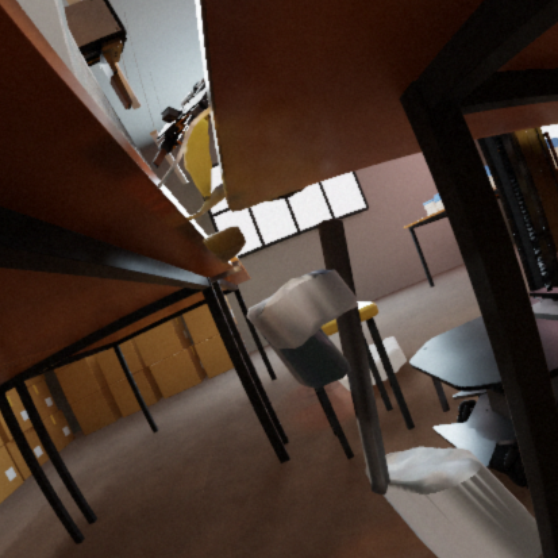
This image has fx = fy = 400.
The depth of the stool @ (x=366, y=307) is 122 centimetres.
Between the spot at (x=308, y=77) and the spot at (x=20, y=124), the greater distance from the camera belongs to the spot at (x=308, y=77).
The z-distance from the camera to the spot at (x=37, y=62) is 15 centimetres.
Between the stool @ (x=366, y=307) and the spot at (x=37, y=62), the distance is 115 centimetres.
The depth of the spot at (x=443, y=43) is 27 centimetres.
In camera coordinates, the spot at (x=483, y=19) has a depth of 22 centimetres.
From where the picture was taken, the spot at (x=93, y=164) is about 29 centimetres away.
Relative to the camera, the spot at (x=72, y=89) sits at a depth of 19 centimetres.
